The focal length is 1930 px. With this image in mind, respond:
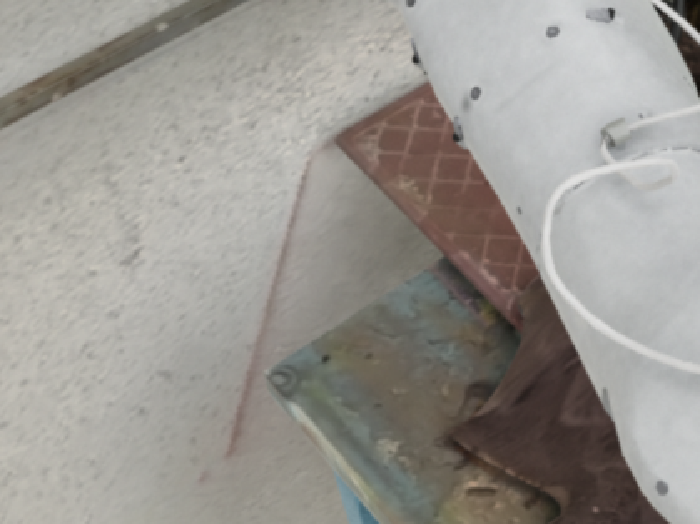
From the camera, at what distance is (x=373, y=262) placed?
1483 mm

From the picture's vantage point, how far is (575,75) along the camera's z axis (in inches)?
28.22

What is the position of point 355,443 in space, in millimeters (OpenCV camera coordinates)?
(3, 112, 1194)

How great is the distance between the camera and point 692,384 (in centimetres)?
61.6

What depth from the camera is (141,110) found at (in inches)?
49.75

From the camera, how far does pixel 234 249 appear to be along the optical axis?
54.81 inches

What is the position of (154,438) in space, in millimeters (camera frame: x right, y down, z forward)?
(-149, 134, 1474)

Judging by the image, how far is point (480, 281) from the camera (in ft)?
4.071

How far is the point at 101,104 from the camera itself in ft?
4.075

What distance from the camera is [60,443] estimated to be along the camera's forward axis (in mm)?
1422

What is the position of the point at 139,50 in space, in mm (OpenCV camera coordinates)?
(-124, -124, 1132)

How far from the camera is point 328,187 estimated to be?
4.606ft
